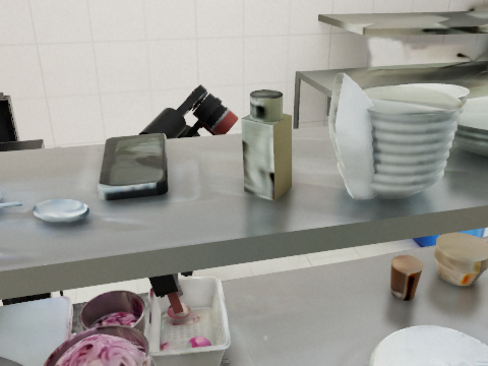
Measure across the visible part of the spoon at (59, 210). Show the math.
True size ≈ 5.8 cm
Endpoints: (32, 210), (89, 210)
Apparent size = 89 - 32 = 57 px
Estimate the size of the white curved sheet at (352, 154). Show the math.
True size ≈ 13.0 cm
Endpoints: (349, 77), (354, 199)
Apparent size = √((354 - 349)² + (199 - 77)²) = 122 px
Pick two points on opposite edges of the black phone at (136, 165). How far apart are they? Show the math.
True size ≈ 7.9 cm
Endpoints: (100, 169), (167, 163)
Apparent size = √((167 - 100)² + (169 - 163)²) = 67 px
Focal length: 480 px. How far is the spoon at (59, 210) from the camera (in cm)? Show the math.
Distance = focal length × true size / apparent size = 480 × 5.8 / 57 = 48.8 cm
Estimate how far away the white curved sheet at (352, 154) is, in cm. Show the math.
Distance = focal length × true size / apparent size = 480 × 13.0 / 122 = 51.1 cm
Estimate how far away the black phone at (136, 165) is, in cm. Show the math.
Distance = focal length × true size / apparent size = 480 × 7.9 / 67 = 56.6 cm
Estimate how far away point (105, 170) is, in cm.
57.3
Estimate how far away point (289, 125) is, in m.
0.535
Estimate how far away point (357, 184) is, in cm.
51.6
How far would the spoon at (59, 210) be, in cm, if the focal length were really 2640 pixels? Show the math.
Distance = focal length × true size / apparent size = 2640 × 5.8 / 57 = 268.6 cm
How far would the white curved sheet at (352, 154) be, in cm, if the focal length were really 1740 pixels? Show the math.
Distance = focal length × true size / apparent size = 1740 × 13.0 / 122 = 185.4 cm
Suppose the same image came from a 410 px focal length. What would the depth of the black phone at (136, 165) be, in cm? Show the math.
Distance = focal length × true size / apparent size = 410 × 7.9 / 67 = 48.3 cm
